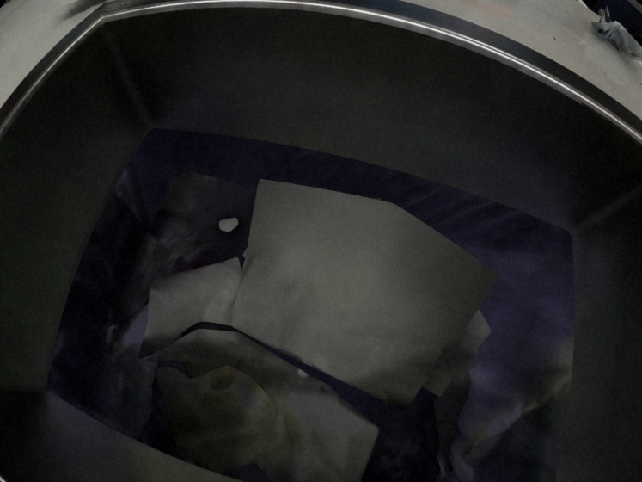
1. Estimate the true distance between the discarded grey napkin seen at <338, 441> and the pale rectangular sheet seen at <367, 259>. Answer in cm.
About 13.2 cm
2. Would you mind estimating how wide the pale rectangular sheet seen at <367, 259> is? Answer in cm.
About 16.7 cm
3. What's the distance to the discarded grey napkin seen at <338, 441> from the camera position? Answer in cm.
About 20.3 cm
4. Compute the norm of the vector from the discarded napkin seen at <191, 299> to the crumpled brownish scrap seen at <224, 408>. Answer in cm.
About 8.5 cm
